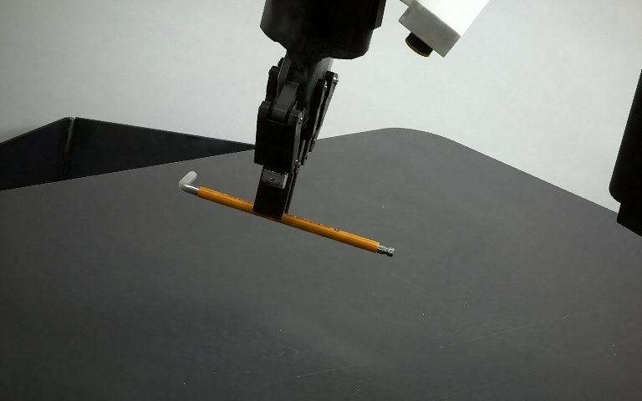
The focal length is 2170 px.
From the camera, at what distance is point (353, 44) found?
143.3 centimetres

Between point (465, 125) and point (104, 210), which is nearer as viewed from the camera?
point (104, 210)

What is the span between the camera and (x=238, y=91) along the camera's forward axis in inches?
99.33

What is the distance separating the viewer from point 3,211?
1.79 metres

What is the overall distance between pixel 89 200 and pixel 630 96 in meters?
0.94

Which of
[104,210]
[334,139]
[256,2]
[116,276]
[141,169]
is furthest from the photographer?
[256,2]

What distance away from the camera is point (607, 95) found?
259.3 cm

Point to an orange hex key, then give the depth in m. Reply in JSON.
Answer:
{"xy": [359, 243], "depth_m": 1.490}

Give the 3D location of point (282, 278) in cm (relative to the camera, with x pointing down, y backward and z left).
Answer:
(6.4, -179.0, 3.2)

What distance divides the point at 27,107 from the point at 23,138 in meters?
0.11

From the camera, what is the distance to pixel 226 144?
251.9cm

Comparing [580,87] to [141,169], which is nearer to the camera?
[141,169]

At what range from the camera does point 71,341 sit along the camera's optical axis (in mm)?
1577

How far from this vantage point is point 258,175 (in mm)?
2029

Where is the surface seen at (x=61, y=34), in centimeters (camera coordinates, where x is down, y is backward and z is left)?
(-18.9, -246.9, 29.5)

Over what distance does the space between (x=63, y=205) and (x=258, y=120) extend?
46.0cm

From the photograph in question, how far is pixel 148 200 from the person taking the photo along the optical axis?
189.5cm

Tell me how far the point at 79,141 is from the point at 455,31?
116.8 cm
